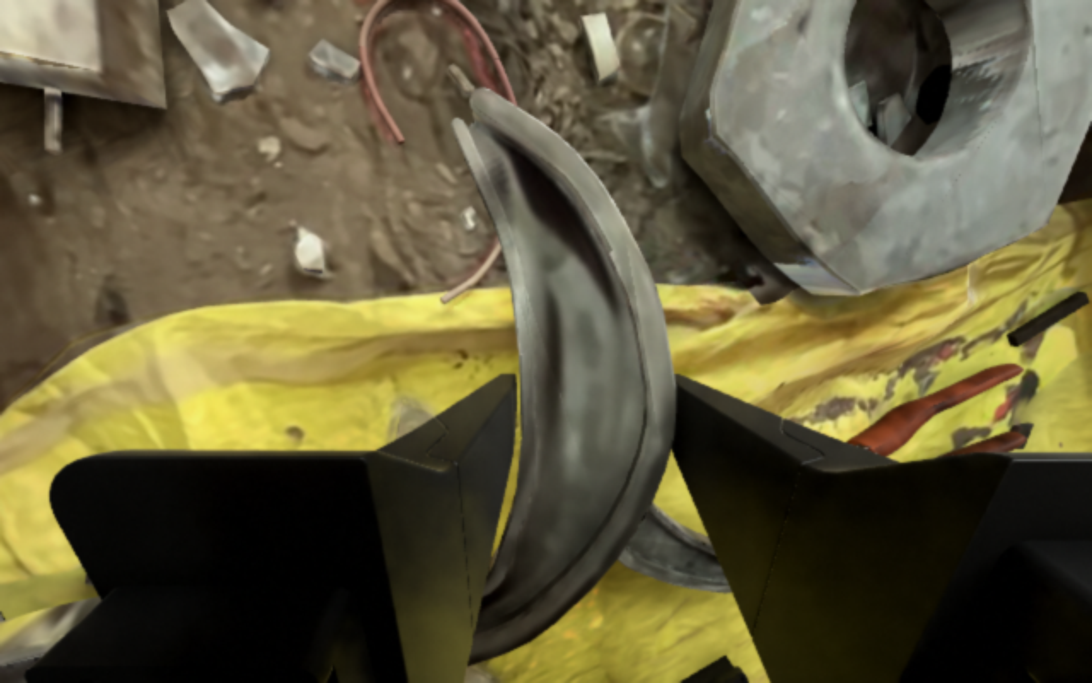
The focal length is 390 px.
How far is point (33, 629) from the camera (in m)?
0.13
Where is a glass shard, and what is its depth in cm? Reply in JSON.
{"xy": [210, 33], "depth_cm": 14.5}
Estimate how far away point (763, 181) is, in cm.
14.3
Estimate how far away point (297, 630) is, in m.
0.03
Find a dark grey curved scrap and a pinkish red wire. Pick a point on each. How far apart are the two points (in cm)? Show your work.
Dark grey curved scrap: pixel (548, 557), depth ≈ 10.3 cm
Pinkish red wire: pixel (383, 5), depth ≈ 15.5 cm
Gap across the image ≈ 19.9 cm
Depth gap = 15.5 - 10.3 = 5.2 cm
Total distance = √(gap across the image² + depth gap²) = √(19.9² + 5.2²) = 20.6 cm
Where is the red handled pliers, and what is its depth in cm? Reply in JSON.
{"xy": [877, 436], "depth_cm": 22.1}
